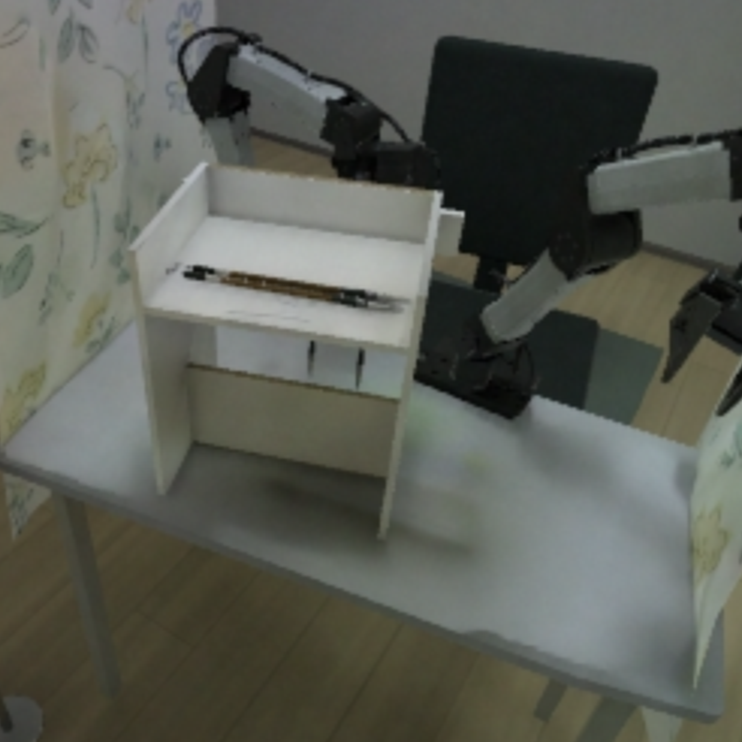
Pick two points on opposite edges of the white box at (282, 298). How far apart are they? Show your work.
Real span ≈ 40.7 cm
Edge pixels: (250, 455), (308, 175)
Span in the image = √((308 - 250)² + (455 - 175)²) = 286 px
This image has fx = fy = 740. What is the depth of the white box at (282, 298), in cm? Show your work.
Depth = focal length × real span / span in the image = 740 × 40.7 / 286 = 105.3 cm
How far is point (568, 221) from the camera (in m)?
0.885
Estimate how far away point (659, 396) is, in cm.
244.4
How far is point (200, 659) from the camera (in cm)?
165.7
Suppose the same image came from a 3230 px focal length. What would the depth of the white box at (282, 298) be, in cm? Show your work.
Depth = focal length × real span / span in the image = 3230 × 40.7 / 286 = 459.7 cm
